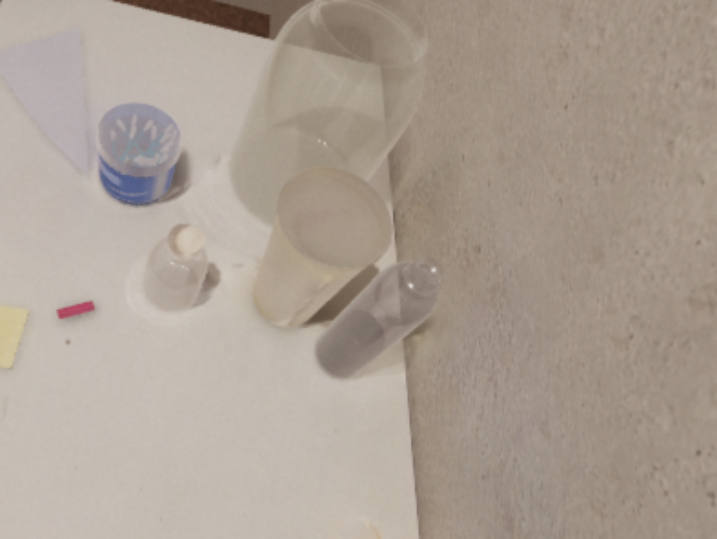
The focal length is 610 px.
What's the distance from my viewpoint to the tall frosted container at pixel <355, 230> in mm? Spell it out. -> Five hundred seventeen millimetres.
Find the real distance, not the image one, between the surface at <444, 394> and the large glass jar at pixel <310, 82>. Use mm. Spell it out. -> Two hundred ninety-six millimetres.
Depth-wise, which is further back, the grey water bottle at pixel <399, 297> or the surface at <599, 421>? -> The grey water bottle at pixel <399, 297>.
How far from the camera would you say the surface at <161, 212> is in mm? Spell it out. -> Six hundred twenty-two millimetres.
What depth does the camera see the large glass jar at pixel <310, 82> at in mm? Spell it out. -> Four hundred ninety-seven millimetres.
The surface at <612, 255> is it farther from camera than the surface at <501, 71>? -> Nope.
